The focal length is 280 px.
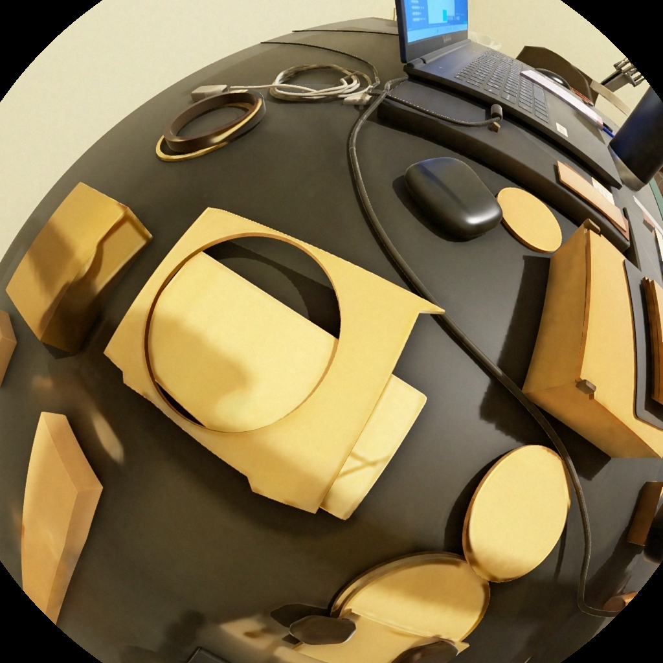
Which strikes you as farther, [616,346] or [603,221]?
[603,221]

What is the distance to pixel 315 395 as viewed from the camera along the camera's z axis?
0.318ft

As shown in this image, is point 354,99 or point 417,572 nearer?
point 417,572

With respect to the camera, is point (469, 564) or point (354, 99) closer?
point (469, 564)

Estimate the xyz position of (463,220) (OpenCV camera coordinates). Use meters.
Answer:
(0.070, -0.059, 0.127)

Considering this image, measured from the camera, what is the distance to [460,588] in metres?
0.077

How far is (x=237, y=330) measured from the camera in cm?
10.8

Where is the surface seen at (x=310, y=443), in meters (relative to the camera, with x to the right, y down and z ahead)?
(-0.007, 0.039, 0.091)

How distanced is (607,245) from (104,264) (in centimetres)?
28.4

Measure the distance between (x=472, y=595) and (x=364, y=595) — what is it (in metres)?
0.053

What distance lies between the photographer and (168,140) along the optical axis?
0.527 feet

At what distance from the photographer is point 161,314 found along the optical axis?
111mm

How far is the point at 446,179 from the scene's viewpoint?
0.135 meters

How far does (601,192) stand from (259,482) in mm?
329

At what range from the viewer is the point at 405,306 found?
107 mm

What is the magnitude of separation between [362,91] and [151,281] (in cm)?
25.0

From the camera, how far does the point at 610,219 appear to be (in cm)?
12.7

